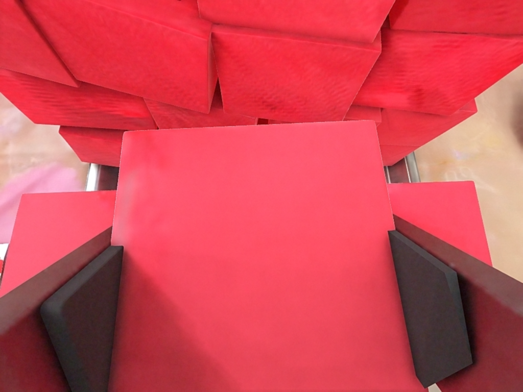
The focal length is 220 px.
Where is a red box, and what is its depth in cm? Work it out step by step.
Position in the image: (259, 86)
Opposite edges: (217, 71), (367, 76)
Apparent span = sqrt((367 - 217)^2 + (76 - 71)^2) = 150 px
Actual span: about 6.5 cm
Depth = focal length * actual span / apparent span = 220 * 6.5 / 150 = 9.5 cm
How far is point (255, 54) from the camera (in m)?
0.089
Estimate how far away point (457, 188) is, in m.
0.117
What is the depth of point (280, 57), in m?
0.090
